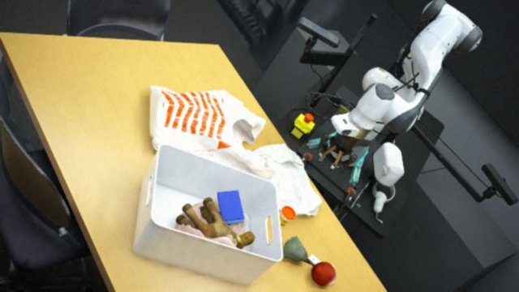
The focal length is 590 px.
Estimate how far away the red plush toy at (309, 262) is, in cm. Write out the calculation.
Real span ~ 19.0 cm
Endpoints: (285, 243), (334, 282)
Apparent span = sqrt((334 - 285)**2 + (282 - 243)**2) = 63 px
Distance from the camera = focal length * real span / apparent span = 590 * 19.0 / 63 = 177.9 cm
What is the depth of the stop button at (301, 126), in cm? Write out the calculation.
Real span ~ 10.9 cm
Endpoints: (294, 136), (311, 115)
Apparent span = sqrt((311 - 294)**2 + (136 - 115)**2) = 27 px
Distance from the camera = focal length * real span / apparent span = 590 * 10.9 / 27 = 238.2 cm
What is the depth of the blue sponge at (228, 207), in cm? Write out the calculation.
Real span ~ 6.4 cm
Endpoints: (219, 209), (241, 205)
Apparent span = sqrt((241 - 219)**2 + (209 - 205)**2) = 22 px
Distance from the camera = focal length * real span / apparent span = 590 * 6.4 / 22 = 171.6 cm
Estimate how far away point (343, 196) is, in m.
2.26
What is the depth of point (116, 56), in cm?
207.2
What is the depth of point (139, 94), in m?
1.99
